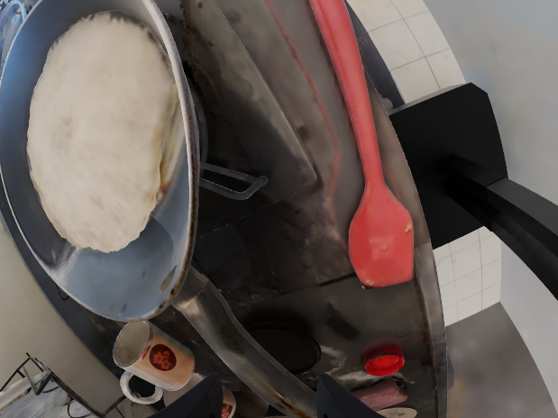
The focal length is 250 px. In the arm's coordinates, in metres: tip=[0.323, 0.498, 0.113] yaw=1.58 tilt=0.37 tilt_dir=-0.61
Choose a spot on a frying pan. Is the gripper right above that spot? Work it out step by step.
Frying pan: at (144, 289)
Where the gripper would land: (309, 224)
Gap right in the image: about -0.105 m
Gap up in the image: about -0.024 m
Image right, in the arm's axes = (cos(yaw), sin(yaw)) = (cos(1.58), sin(1.58)) = (-0.009, 1.000)
Image up, in the arm's axes = (-sin(yaw), cos(yaw)) = (-1.000, -0.009)
Move = gap right * image right + gap up * image up = -0.105 * (-0.009, 1.000) + (-0.024) * (-1.000, -0.009) = (0.025, -0.105) m
New position = tip + move = (0.323, 0.498) + (0.025, -0.105) = (0.348, 0.393) m
Length of the move = sqrt(0.025^2 + (-0.105)^2) = 0.108 m
Lined up (within 0.02 m)? 0.108 >= 0.02, so no
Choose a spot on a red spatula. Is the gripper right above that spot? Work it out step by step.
Red spatula: at (370, 227)
Where the gripper would land: (309, 224)
Gap right in the image: about 0.049 m
Gap up in the image: about 0.007 m
Image right, in the arm's axes = (cos(yaw), sin(yaw)) = (cos(1.58), sin(1.58)) = (-0.009, 1.000)
Image up, in the arm's axes = (-sin(yaw), cos(yaw)) = (-1.000, -0.009)
Move = gap right * image right + gap up * image up = 0.049 * (-0.009, 1.000) + 0.007 * (-1.000, -0.009) = (-0.007, 0.049) m
New position = tip + move = (0.323, 0.498) + (-0.007, 0.049) = (0.316, 0.547) m
Length of the move = sqrt((-0.007)^2 + 0.049^2) = 0.049 m
Lined up (within 0.02 m)? 0.049 >= 0.02, so no
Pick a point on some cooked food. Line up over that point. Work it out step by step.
Cooked food: at (96, 101)
Where the gripper would land: (309, 224)
Gap right in the image: about -0.128 m
Gap up in the image: about 0.106 m
Image right, in the arm's axes = (cos(yaw), sin(yaw)) = (cos(1.58), sin(1.58)) = (-0.009, 1.000)
Image up, in the arm's axes = (-sin(yaw), cos(yaw)) = (-1.000, -0.009)
Move = gap right * image right + gap up * image up = -0.128 * (-0.009, 1.000) + 0.106 * (-1.000, -0.009) = (-0.105, -0.129) m
New position = tip + move = (0.323, 0.498) + (-0.105, -0.129) = (0.218, 0.369) m
Length of the move = sqrt((-0.105)^2 + (-0.129)^2) = 0.166 m
Already lined up (within 0.02 m)? 0.166 >= 0.02, so no
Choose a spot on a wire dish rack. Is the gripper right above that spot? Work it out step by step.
Wire dish rack: at (59, 382)
Where the gripper would land: (309, 224)
Gap right in the image: about -0.237 m
Gap up in the image: about -0.148 m
Image right, in the arm's axes = (cos(yaw), sin(yaw)) = (cos(1.58), sin(1.58)) = (-0.009, 1.000)
Image up, in the arm's axes = (-sin(yaw), cos(yaw)) = (-1.000, -0.009)
Move = gap right * image right + gap up * image up = -0.237 * (-0.009, 1.000) + (-0.148) * (-1.000, -0.009) = (0.150, -0.236) m
New position = tip + move = (0.323, 0.498) + (0.150, -0.236) = (0.473, 0.262) m
Length of the move = sqrt(0.150^2 + (-0.236)^2) = 0.280 m
Lined up (within 0.02 m)? 0.280 >= 0.02, so no
